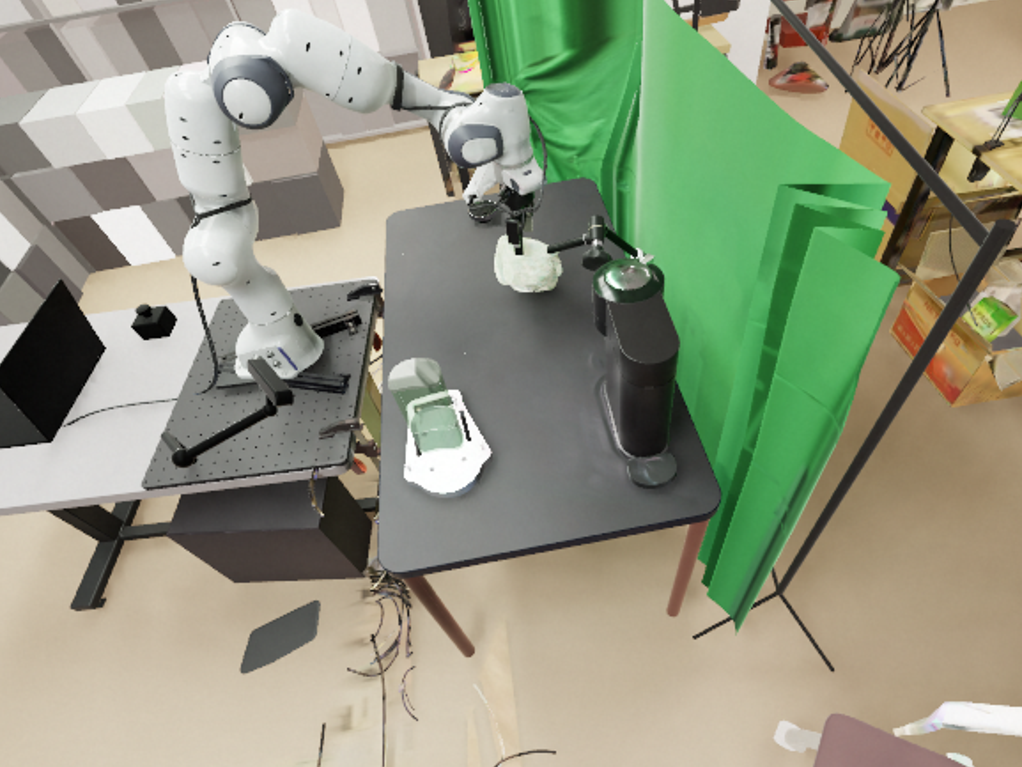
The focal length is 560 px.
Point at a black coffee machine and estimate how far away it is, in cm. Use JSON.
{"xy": [634, 349], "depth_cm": 95.5}
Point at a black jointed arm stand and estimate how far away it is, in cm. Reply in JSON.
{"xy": [597, 229], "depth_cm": 127.8}
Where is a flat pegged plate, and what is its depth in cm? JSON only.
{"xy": [466, 468], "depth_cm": 117.6}
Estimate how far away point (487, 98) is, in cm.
107.1
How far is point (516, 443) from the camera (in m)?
1.230
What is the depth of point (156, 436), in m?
1.355
